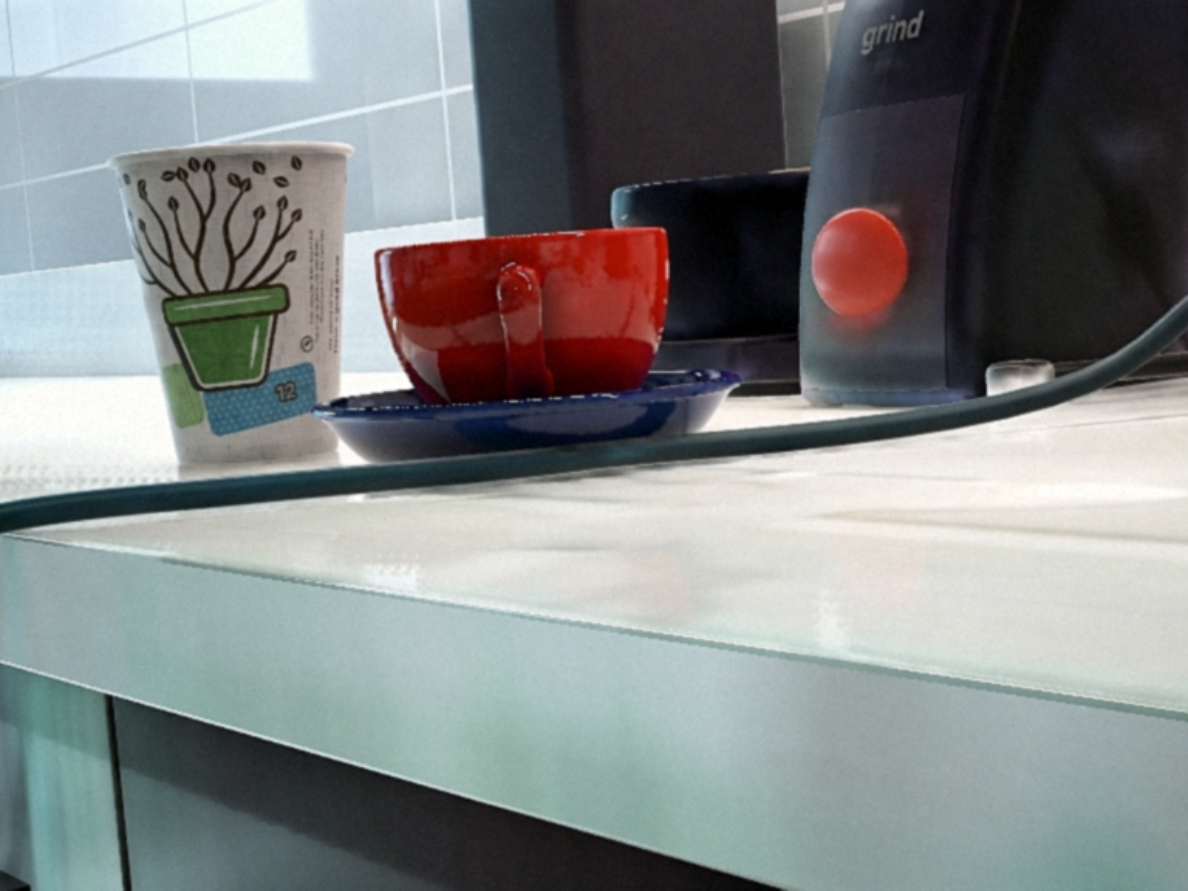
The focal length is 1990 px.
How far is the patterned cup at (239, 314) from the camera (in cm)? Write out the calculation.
True span ≈ 11.3 cm
Edges: (229, 144), (249, 460)
Apparent span = √((249 − 229)² + (460 − 144)²) = 317 px
Depth = focal length × true span / apparent span = 1990 × 11.3 / 317 = 70.9 cm
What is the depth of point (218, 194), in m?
0.70
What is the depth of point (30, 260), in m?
2.08
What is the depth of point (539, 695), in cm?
34.8
